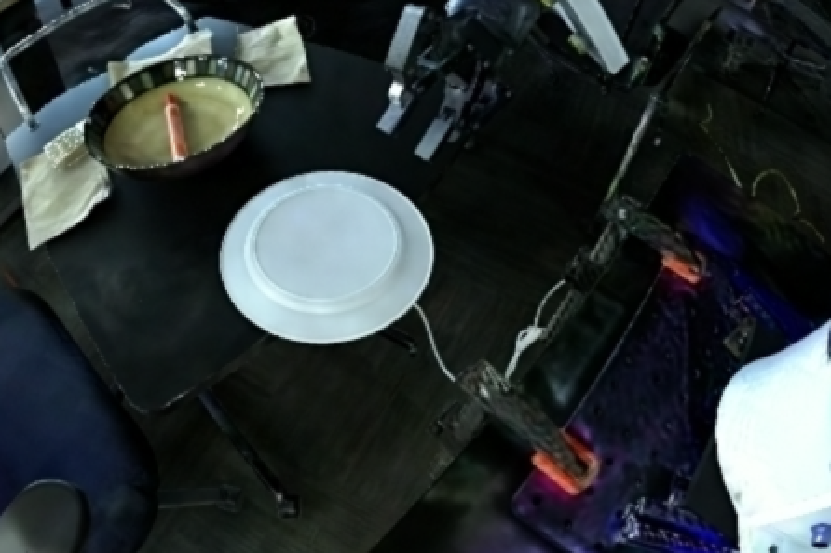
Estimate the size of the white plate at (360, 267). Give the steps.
True size ≈ 18.9 cm
Edges: (220, 256), (433, 256)
Size in the image = 433 − 220 = 213 px
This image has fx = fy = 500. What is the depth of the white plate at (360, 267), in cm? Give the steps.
Distance from the camera = focal length × true size / size in the image = 500 × 18.9 / 213 = 44.4 cm
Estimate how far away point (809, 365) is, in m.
0.209
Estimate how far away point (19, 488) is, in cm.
48.3
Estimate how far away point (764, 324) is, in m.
0.318
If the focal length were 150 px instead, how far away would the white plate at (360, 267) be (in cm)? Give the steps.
Distance from the camera = focal length × true size / size in the image = 150 × 18.9 / 213 = 13.3 cm
